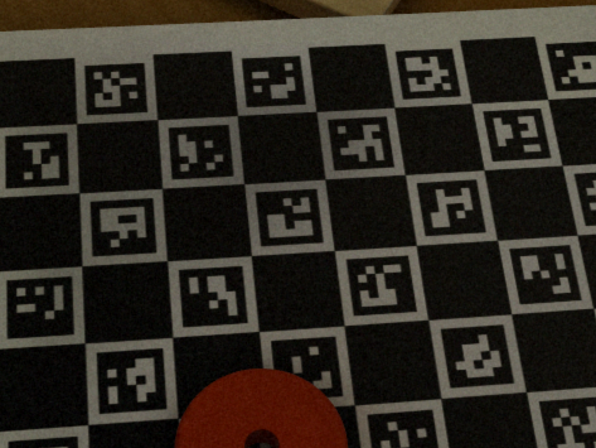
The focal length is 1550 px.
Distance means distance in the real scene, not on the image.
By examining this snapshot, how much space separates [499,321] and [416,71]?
0.073 metres

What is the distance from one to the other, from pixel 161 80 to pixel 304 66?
0.037m

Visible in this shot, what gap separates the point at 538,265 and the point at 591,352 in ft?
0.083

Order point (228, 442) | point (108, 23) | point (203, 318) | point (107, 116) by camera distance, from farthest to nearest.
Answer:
point (108, 23) → point (107, 116) → point (203, 318) → point (228, 442)

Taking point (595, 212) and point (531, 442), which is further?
point (595, 212)

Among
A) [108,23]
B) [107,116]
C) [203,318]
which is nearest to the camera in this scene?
[203,318]

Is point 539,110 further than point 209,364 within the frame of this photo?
Yes

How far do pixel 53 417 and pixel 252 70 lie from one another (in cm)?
10.6

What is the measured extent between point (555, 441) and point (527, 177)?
0.230ft

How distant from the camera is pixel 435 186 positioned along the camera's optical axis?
1.254 ft

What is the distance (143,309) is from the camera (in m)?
0.361

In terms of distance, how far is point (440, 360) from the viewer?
359 mm

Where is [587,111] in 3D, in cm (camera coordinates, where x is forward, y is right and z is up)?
(39.6, 7.4, 2.9)

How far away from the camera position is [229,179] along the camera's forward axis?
380 millimetres

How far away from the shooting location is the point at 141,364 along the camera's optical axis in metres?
0.354

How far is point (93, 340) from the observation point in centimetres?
35.6

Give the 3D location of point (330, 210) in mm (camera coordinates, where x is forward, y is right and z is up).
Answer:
(377, 8, 3)

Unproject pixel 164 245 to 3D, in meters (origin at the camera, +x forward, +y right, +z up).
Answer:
(0.369, -0.032, -0.005)

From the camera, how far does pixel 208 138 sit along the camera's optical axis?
0.385 meters

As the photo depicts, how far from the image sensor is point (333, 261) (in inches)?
14.56

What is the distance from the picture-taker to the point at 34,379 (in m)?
0.350

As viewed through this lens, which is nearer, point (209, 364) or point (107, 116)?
point (209, 364)

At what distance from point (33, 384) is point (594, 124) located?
6.10 inches
